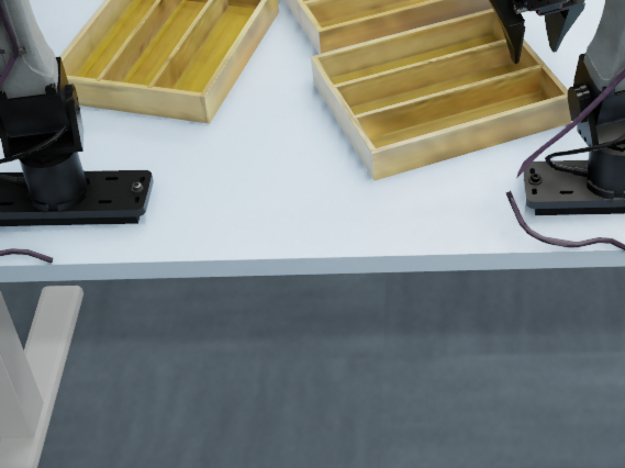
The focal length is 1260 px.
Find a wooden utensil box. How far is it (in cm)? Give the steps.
Pixel: (443, 89)
Edge pixels: (337, 120), (541, 60)
Apparent span = sqrt((541 - 337)^2 + (120 - 60)^2) = 213 px
Physical span: about 26.0 cm
Depth = focal length * physical span / apparent span = 1260 * 26.0 / 213 = 153.8 cm
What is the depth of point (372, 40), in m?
1.56
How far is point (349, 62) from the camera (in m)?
1.57
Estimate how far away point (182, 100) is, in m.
1.51
